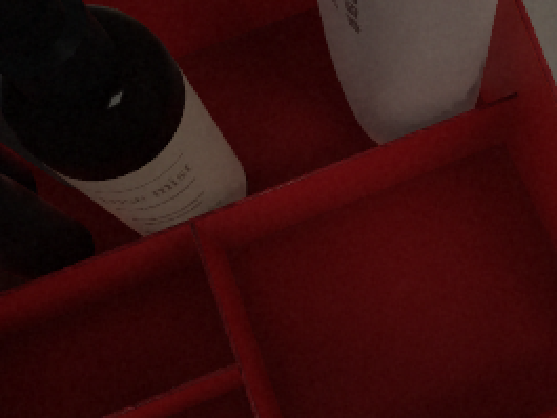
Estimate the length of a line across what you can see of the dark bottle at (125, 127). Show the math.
True size ~ 4.0 cm
Opposite edges: (56, 174), (190, 84)
Apparent size = sqrt((190 - 56)**2 + (174 - 84)**2) = 161 px
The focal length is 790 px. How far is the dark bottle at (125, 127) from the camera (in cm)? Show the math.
Distance from the camera = focal length * true size / apparent size = 790 * 4.0 / 161 = 19.6 cm
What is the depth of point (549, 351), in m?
0.268
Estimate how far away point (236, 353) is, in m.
0.229
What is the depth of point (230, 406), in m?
0.265
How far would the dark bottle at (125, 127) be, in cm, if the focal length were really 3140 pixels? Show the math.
Distance from the camera = focal length * true size / apparent size = 3140 * 4.0 / 161 = 78.0 cm
